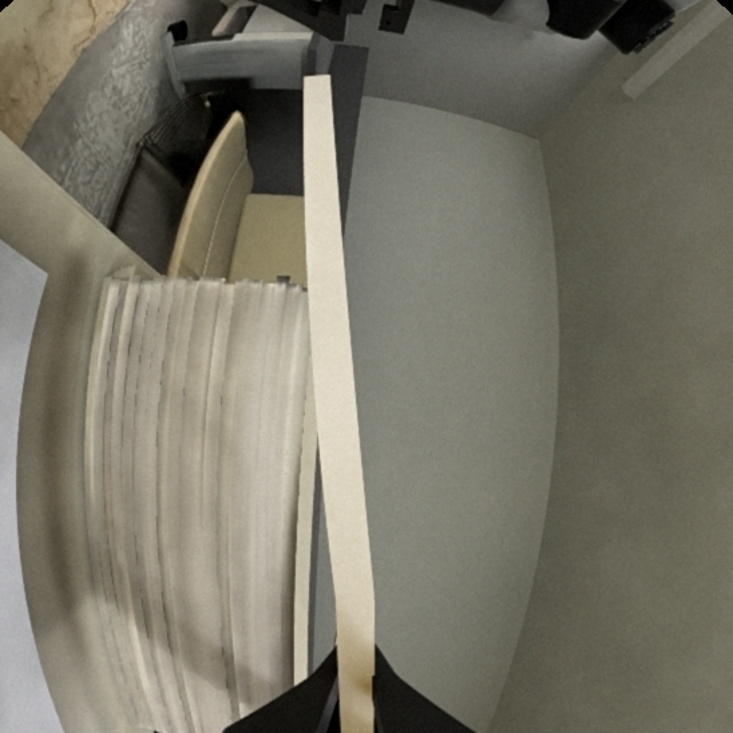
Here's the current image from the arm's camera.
The camera is separated from pixel column 335, row 563 by 8.6 cm.
In camera coordinates, pixel column 174, row 348 has a depth of 25.5 cm.
distance from pixel column 266, row 479 to pixel column 181, row 218 is roughly 115.0 cm
The straight-line distance between pixel column 335, row 563 and pixel column 174, row 348 is 22.9 cm.
By my estimate, pixel column 181, row 218 is 106.9 cm from the camera.
The distance separating pixel column 324, row 248 and pixel column 146, row 622 is roughly 33.3 cm.
In this image, the depth of pixel column 266, row 479 is roughly 25.2 cm.
The photo places pixel column 146, row 622 at a depth of 22.2 cm.
